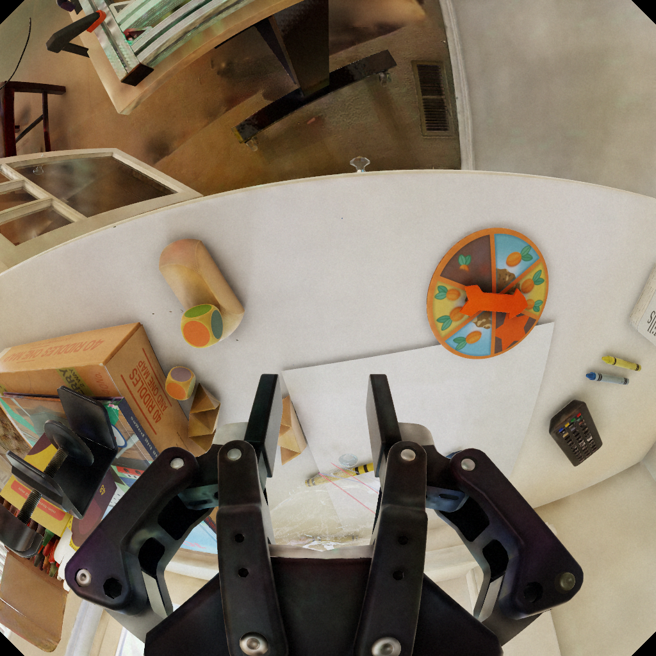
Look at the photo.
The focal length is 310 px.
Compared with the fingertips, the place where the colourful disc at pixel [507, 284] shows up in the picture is higher.
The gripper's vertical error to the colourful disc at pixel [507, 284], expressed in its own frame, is 0.8 inches up.
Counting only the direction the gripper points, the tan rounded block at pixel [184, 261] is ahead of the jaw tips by 2.3 inches.
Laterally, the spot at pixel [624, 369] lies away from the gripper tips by 12.9 inches right.
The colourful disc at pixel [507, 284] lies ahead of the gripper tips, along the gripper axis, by 2.9 inches.
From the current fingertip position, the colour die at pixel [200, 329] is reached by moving 2.6 inches left, 0.3 inches up and 1.4 inches forward.
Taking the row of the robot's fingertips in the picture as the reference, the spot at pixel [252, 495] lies below it.
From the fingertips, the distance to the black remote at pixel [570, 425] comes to 10.9 inches.
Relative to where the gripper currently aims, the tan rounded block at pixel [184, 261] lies 3.2 inches left and 1.6 inches up.
